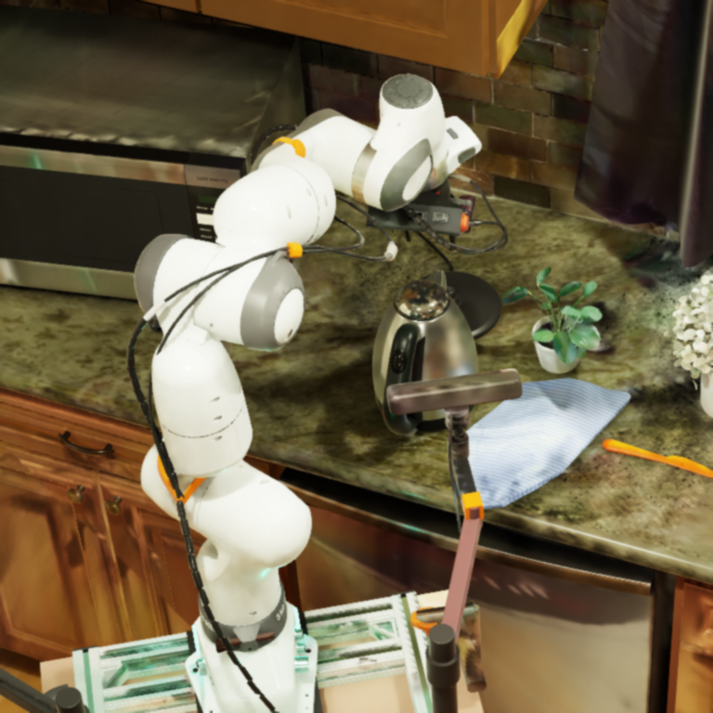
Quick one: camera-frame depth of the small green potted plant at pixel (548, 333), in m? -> 3.32 meters.
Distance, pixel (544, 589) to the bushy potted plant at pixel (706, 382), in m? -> 0.39 meters.
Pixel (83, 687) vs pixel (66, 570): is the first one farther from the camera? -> No.
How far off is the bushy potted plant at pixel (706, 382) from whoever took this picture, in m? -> 3.23 meters.
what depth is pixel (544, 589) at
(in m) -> 3.25 meters.
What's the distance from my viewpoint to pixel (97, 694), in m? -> 3.11 meters.
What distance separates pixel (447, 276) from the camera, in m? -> 3.51 meters.
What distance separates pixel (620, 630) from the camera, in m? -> 3.24 meters.
